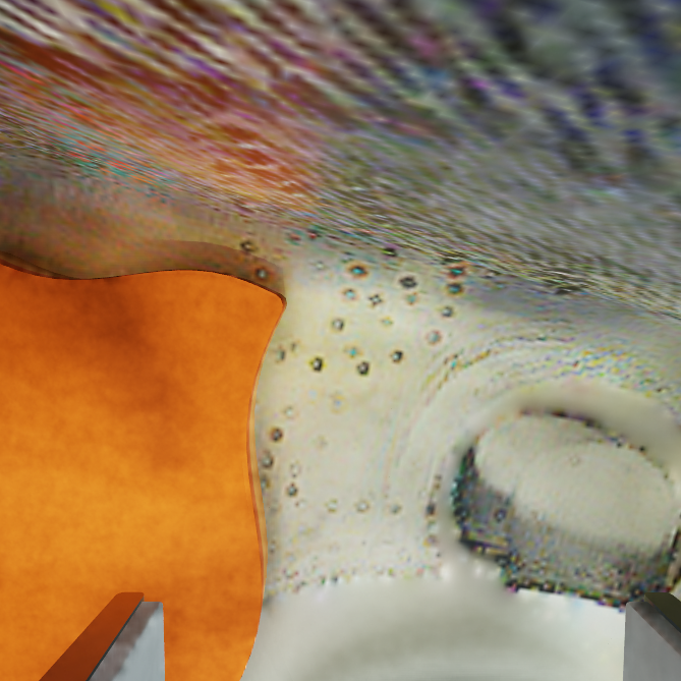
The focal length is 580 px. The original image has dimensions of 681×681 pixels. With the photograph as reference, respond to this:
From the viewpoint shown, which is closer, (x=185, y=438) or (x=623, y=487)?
(x=185, y=438)

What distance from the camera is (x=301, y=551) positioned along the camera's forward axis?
15.7 cm

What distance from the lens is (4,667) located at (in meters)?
0.133

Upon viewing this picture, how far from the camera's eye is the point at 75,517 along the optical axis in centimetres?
13.1

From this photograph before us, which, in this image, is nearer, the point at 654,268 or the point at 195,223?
the point at 654,268

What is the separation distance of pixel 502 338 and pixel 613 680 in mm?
107

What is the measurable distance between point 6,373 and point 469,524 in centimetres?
12.2

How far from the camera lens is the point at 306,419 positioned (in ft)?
0.504

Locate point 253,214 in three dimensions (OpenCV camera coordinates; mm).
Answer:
(-19, -27, 127)

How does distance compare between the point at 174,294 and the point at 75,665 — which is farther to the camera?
the point at 174,294

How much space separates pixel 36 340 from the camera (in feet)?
0.417

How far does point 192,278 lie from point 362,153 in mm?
73

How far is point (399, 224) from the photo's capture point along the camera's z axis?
10.2 centimetres

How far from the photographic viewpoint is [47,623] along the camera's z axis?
13.3 centimetres

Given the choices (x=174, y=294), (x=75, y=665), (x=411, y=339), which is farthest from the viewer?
(x=411, y=339)

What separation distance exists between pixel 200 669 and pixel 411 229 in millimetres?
112

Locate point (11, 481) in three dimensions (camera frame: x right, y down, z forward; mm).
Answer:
(-74, 32, 129)

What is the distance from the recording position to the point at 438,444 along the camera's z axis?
15.6 centimetres

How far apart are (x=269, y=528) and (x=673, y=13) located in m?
0.148

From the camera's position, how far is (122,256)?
0.145m

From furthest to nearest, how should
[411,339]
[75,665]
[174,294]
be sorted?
[411,339] > [174,294] > [75,665]

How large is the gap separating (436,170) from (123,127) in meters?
0.044

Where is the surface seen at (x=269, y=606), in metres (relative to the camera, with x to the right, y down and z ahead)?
(-0.020, 0.073, 0.158)
